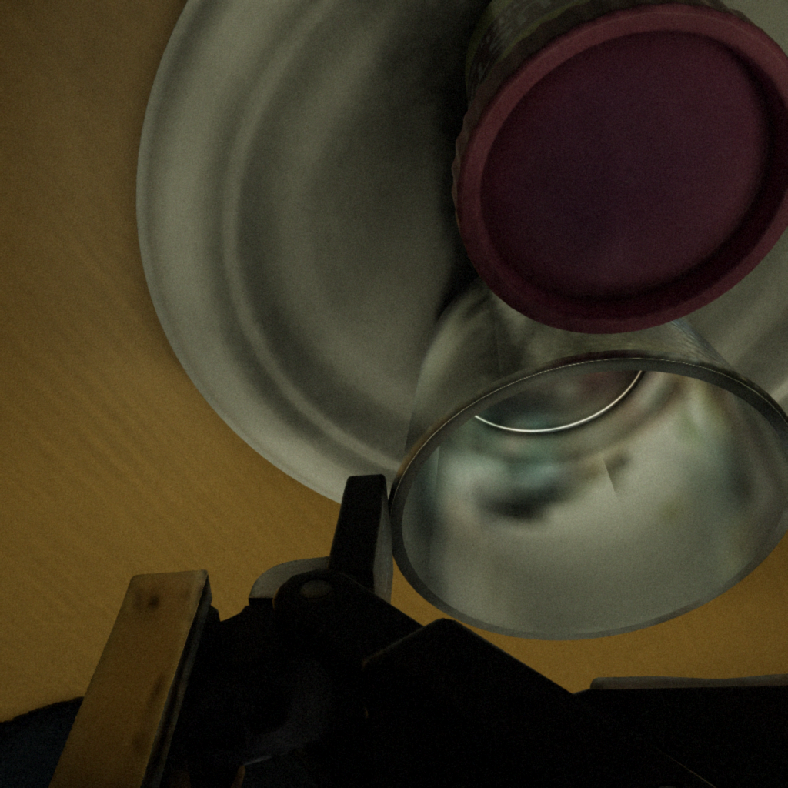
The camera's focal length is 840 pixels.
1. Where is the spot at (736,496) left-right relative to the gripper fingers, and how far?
Right: 1.2 inches
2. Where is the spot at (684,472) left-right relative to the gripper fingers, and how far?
Right: 0.9 inches
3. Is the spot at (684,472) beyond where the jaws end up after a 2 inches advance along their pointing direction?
No
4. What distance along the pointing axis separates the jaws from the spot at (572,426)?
1.9 inches
